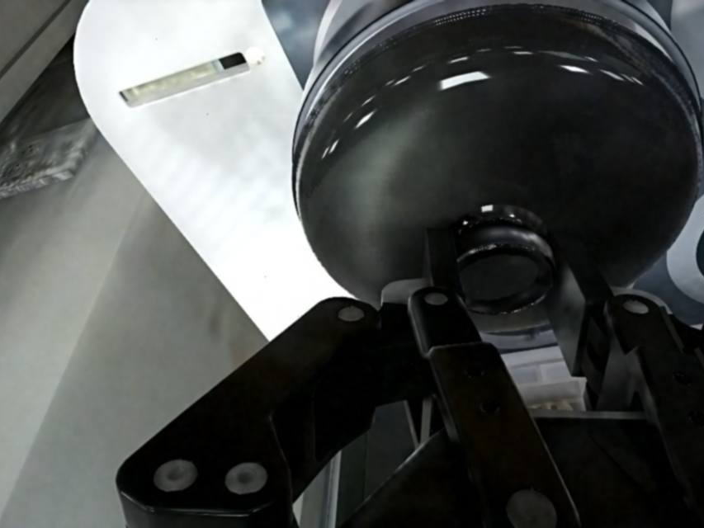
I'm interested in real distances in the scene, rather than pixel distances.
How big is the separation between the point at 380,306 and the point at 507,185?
6.7 cm

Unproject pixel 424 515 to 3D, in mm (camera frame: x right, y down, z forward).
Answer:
(9, 33, 77)

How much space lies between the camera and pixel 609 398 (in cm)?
11.3

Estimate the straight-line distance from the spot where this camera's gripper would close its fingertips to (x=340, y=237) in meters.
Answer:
0.04

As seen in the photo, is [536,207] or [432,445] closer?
[432,445]

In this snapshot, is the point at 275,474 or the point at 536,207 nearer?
the point at 275,474

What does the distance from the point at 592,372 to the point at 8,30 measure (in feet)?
2.26

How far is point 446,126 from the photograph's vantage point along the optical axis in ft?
0.47

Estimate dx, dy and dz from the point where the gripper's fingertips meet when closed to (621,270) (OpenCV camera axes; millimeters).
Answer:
(41, 2, 10)

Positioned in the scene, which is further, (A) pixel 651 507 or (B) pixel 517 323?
(B) pixel 517 323

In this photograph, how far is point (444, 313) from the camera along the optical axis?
0.380ft

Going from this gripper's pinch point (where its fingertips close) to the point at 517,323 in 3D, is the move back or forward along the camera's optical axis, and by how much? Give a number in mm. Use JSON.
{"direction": "forward", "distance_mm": 35}

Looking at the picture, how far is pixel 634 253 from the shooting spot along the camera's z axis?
0.563 feet

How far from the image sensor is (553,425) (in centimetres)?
9.3

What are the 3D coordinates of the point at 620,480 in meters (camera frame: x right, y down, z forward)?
(0.037, 0.030, 0.082)

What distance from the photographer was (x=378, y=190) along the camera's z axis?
15.8 centimetres

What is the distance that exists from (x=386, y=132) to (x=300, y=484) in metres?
0.08

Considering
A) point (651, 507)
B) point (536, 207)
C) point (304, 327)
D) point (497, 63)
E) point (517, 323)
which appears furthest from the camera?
point (517, 323)

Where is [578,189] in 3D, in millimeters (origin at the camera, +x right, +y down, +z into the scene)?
(59, -19, 153)

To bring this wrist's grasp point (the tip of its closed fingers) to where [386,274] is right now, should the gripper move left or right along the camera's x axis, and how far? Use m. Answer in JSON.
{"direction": "left", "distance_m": 0.029}

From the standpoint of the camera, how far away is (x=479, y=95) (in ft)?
0.45

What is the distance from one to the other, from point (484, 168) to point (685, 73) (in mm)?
62

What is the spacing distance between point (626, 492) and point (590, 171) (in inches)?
3.57

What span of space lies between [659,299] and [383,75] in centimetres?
8.2

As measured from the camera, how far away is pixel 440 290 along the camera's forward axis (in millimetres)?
124

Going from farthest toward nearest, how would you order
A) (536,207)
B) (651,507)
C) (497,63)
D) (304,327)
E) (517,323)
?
1. (517,323)
2. (536,207)
3. (497,63)
4. (304,327)
5. (651,507)

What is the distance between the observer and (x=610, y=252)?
0.559 ft
